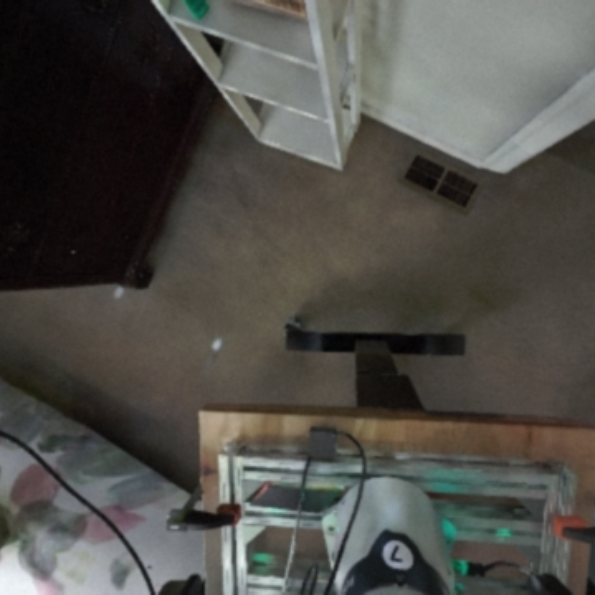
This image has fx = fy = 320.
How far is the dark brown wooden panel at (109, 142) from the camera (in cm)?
90.0
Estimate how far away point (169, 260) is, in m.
1.29
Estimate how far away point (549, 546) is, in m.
0.45
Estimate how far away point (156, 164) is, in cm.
106.6
